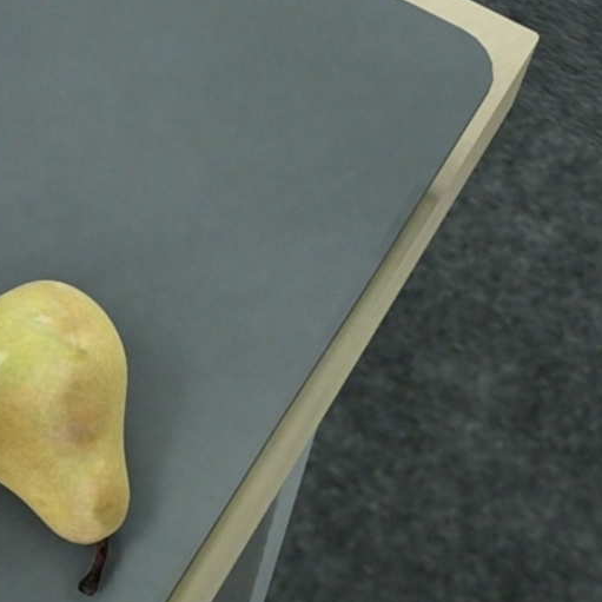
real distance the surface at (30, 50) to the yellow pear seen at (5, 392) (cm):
20.5
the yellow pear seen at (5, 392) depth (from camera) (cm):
43.0
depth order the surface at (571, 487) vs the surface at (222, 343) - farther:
surface at (571, 487)
